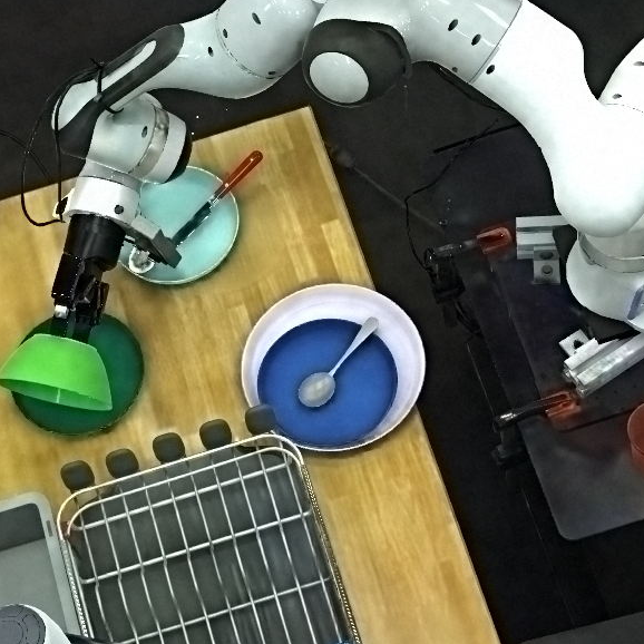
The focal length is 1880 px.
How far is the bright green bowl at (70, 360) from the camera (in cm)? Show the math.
Real size ≈ 13.2 cm
Edges: (7, 358), (107, 381)
Apparent size = √((107 − 7)² + (381 − 358)²) = 103 px
Distance = focal length × real size ÷ apparent size = 1880 × 13.2 ÷ 103 = 240.9 cm
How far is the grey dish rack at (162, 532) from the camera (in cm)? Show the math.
Real size ≈ 32.5 cm
Edges: (81, 629), (334, 552)
Apparent size = √((334 − 81)² + (629 − 552)²) = 264 px
Distance = focal length × real size ÷ apparent size = 1880 × 32.5 ÷ 264 = 231.4 cm
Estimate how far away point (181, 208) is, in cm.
263.6
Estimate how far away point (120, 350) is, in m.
2.56
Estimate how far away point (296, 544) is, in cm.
237.9
